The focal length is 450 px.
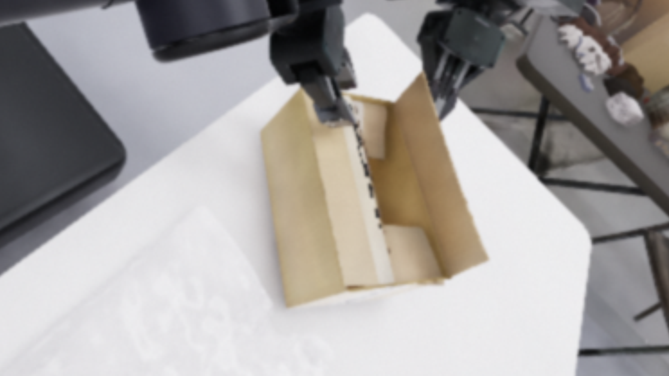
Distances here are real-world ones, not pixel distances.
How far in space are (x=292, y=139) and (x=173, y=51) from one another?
0.913ft

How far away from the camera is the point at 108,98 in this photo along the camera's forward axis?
4.287 feet

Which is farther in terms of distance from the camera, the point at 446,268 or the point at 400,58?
the point at 400,58

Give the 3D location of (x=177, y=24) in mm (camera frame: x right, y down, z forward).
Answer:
(-85, -87, 218)

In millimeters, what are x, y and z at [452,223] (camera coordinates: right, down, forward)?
(112, 31, 489)

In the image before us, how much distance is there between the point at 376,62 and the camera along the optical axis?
0.782 metres

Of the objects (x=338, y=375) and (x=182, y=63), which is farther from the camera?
(x=182, y=63)

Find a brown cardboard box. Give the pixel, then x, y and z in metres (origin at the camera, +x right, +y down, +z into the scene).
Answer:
(367, 200), at (0.027, 0.008, 0.480)

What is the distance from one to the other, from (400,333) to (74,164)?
79.8 centimetres

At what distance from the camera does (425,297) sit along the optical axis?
61.9 cm

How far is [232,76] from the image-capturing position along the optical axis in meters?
1.641

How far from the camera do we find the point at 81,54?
1.307 metres

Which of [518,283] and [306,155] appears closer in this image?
[306,155]

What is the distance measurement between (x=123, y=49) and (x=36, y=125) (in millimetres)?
585

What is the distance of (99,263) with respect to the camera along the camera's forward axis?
39.7 centimetres

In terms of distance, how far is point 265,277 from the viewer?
493mm

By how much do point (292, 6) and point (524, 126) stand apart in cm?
219.2

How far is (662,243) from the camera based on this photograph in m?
1.975
